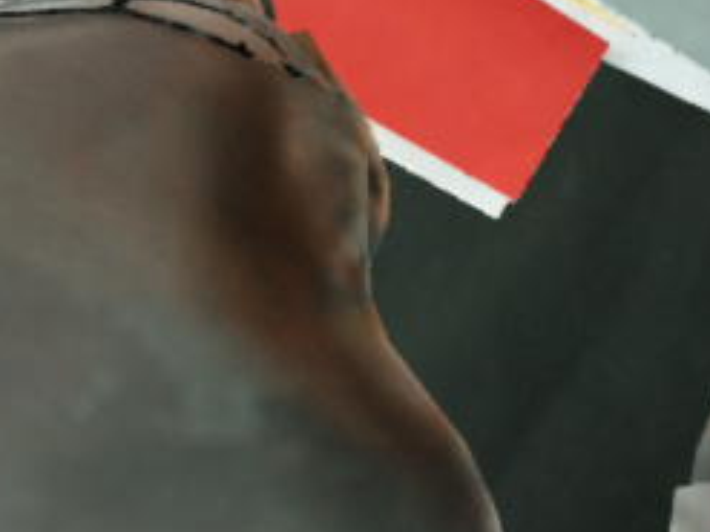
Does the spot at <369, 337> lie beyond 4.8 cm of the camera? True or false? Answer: true
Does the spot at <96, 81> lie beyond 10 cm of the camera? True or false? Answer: false
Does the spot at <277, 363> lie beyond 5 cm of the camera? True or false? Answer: true
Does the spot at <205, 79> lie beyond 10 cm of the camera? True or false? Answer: false
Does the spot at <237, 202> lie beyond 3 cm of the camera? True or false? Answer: true
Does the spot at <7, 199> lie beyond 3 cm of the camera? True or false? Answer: true
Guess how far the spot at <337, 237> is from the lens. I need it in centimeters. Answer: 7.2
